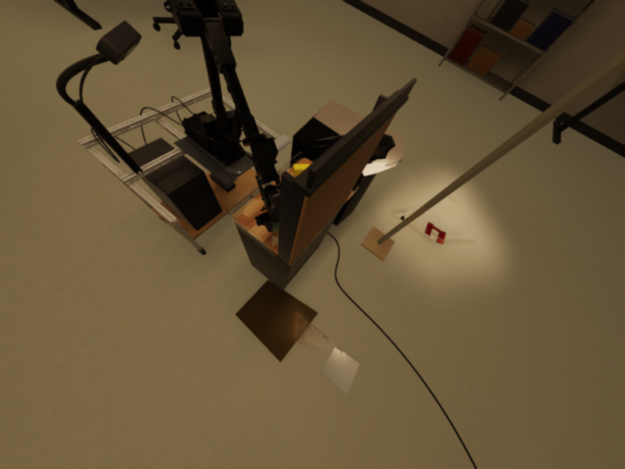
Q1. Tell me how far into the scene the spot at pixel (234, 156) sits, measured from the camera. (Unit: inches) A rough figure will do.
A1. 25

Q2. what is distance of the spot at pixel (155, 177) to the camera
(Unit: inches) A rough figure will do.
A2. 27

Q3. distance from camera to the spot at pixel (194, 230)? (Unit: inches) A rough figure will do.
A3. 37

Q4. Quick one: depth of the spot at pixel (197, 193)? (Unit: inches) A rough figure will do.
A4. 31

